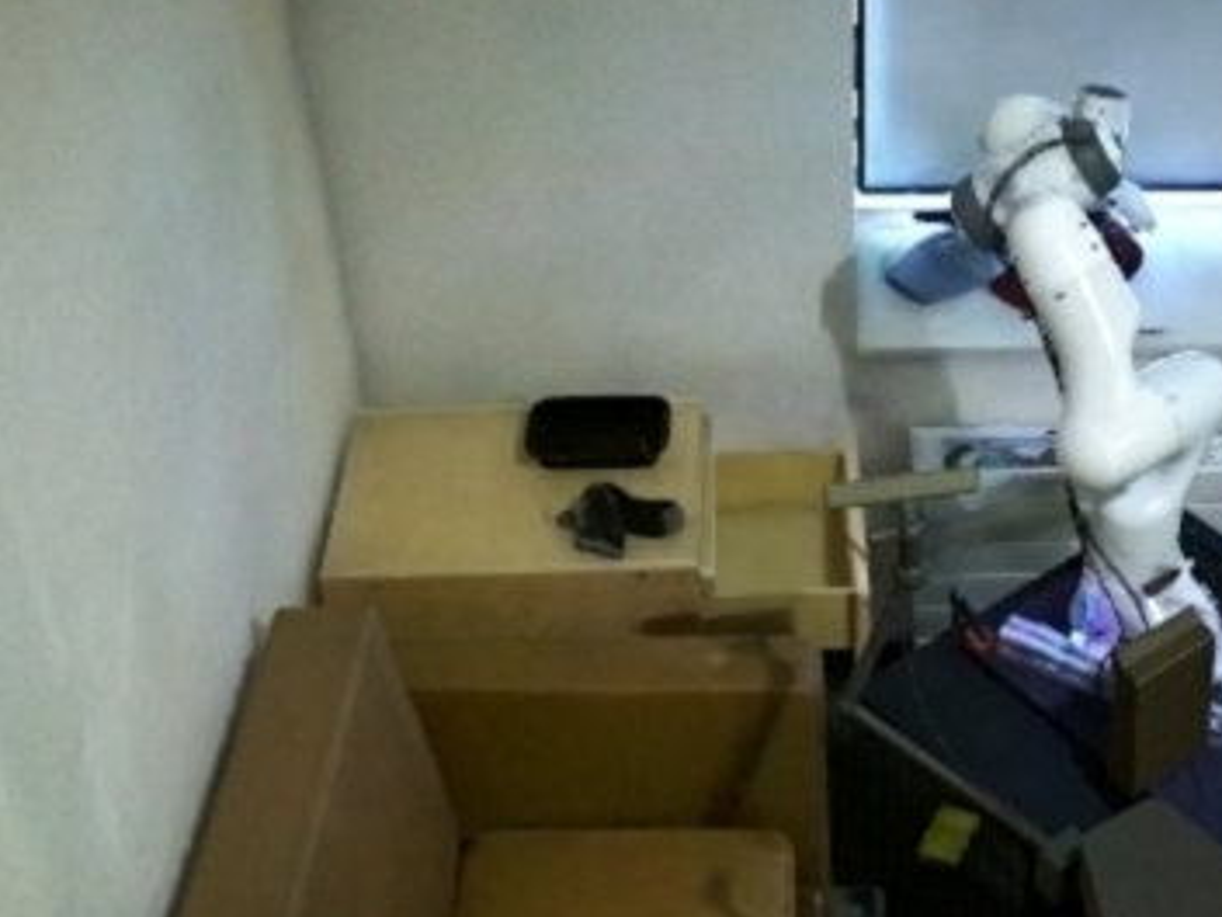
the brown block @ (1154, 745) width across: 0.12m
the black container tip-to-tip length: 0.23m
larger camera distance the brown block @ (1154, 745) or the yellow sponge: The yellow sponge
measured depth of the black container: 3.12m
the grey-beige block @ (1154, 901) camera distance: 2.25m
